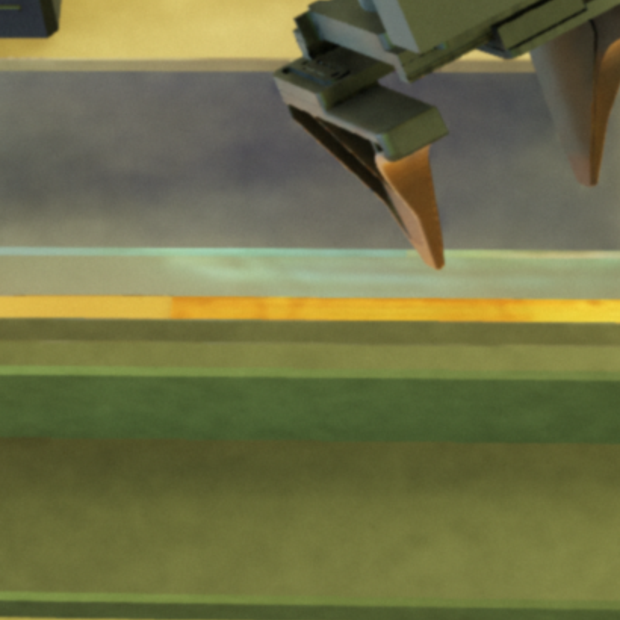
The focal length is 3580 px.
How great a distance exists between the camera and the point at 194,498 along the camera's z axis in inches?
32.51

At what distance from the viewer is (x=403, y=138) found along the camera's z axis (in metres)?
1.094

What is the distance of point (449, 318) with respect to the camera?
1266mm

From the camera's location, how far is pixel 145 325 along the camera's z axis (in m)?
0.849

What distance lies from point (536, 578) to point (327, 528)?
49 millimetres

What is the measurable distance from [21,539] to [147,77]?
116.8cm

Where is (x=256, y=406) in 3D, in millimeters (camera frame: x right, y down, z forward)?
(-12, 22, 816)

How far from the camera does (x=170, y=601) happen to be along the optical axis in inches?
32.06

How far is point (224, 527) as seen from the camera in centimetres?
82.2

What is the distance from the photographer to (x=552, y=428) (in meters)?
0.819

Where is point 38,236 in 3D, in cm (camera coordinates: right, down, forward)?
(-14.6, -3.9, 192.9)

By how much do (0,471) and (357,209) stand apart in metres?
1.101

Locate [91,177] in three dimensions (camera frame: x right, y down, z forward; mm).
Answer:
(-119, -72, 1946)

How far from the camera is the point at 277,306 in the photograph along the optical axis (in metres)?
1.273

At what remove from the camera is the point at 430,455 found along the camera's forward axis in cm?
82.7

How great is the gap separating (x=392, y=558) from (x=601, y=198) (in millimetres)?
1119
